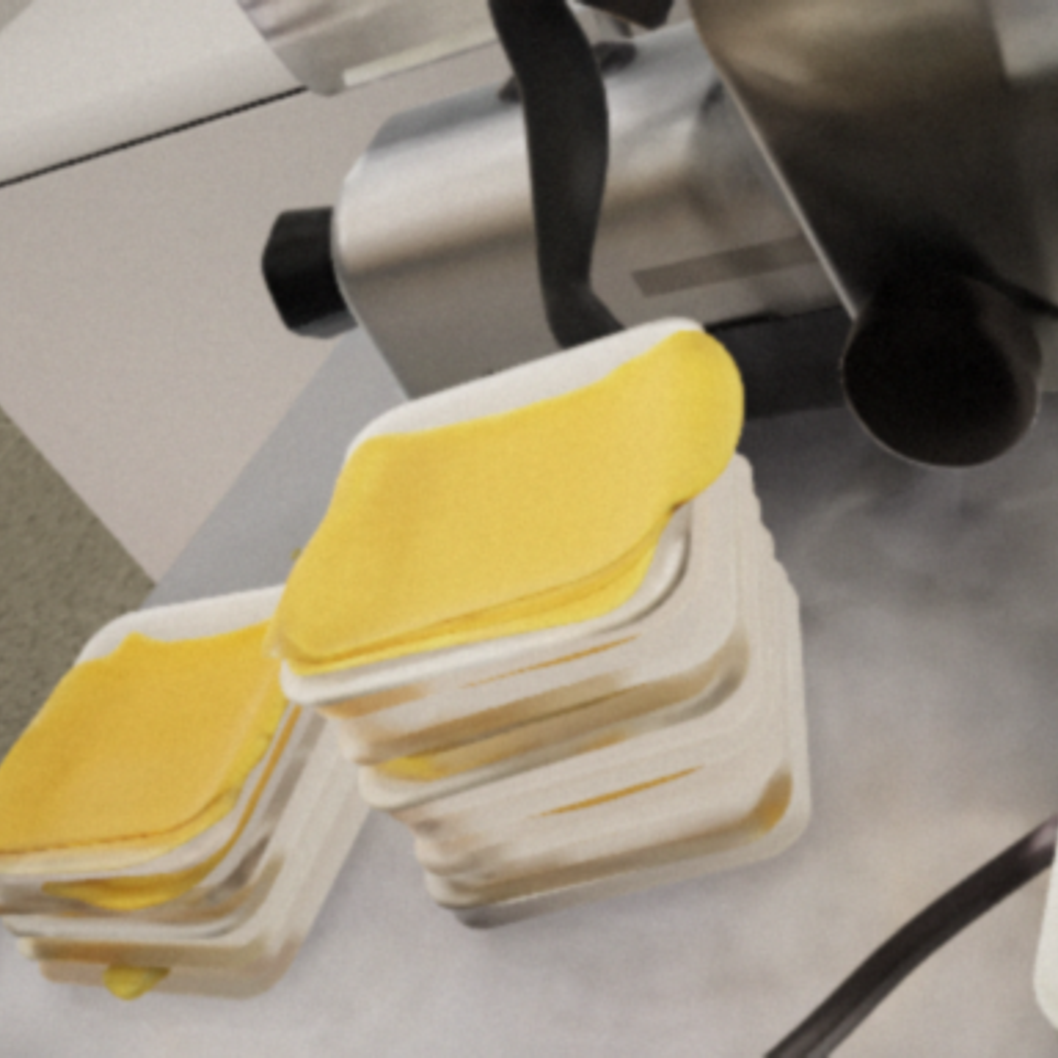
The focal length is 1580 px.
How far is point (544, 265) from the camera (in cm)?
55.7
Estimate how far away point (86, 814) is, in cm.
56.4
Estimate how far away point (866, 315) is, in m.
0.541
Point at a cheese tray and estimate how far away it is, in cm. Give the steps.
Position in the image: (414, 593)
Opposite edges: (281, 593), (737, 441)
Size in pixels = √((737 - 281)² + (593 - 441)²) = 481 px
Physical size ≈ 14.7 cm
Depth = focal length · physical size / size in pixels = 1580 · 14.7 / 481 = 48.3 cm
